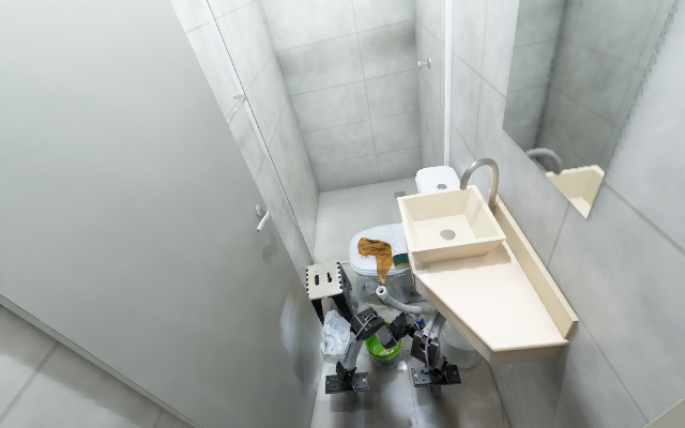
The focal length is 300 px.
The depth of the orange cloth located at (378, 250) is 1711mm.
From where the picture was taken, the round waste bin located at (450, 352) is about 1546mm away.
The range from the camera to the white corrugated drain hose located at (415, 310) is 1424mm.
The distance between the lens and point (269, 378) is 1172mm.
The distance from the camera to point (140, 109) is 696mm.
The orange cloth located at (378, 250) and point (140, 109) are 1293mm apart.
Point (4, 259) sits 453mm from the camera.
